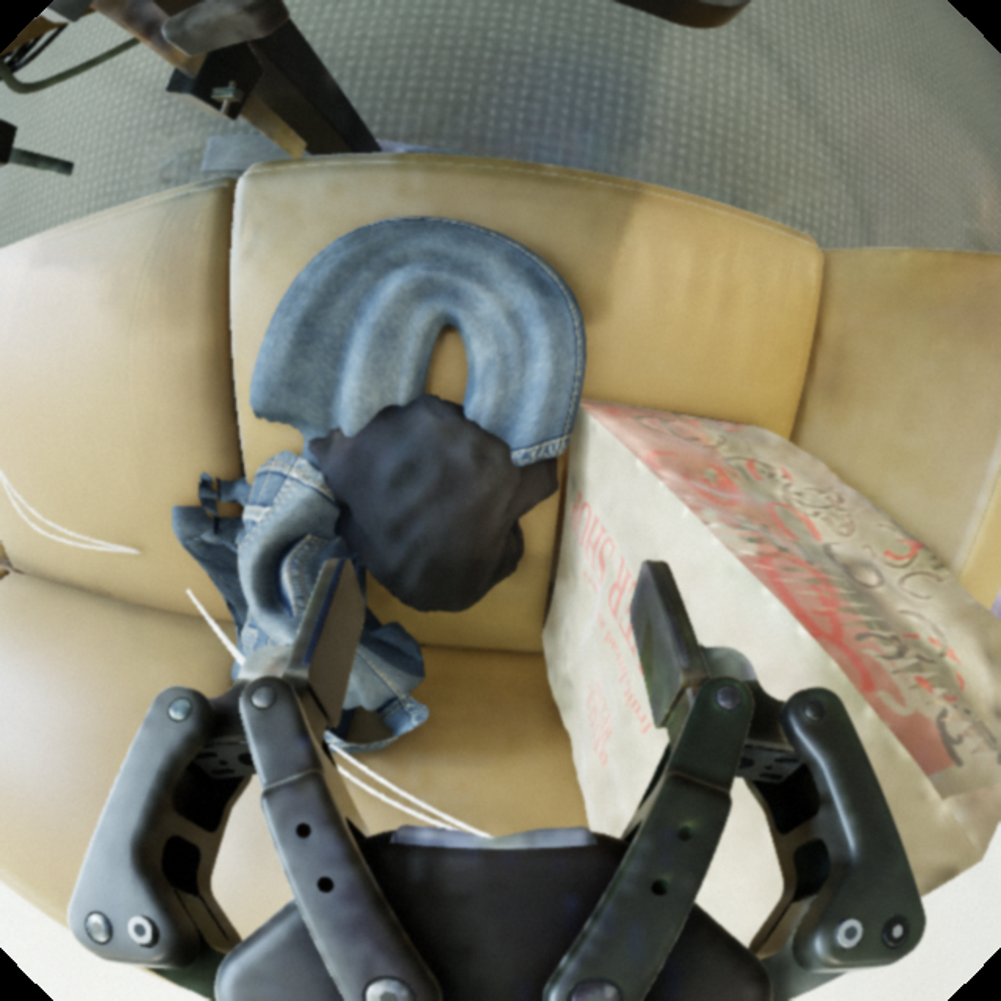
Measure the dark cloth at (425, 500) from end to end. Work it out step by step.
Actual size: about 21.4 cm
Edge pixels: (312, 438), (522, 553)
Size in pixels = sqrt((522 - 312)^2 + (553 - 438)^2) = 239 px
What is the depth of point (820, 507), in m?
0.267
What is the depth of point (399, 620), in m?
0.505
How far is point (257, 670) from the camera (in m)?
0.084
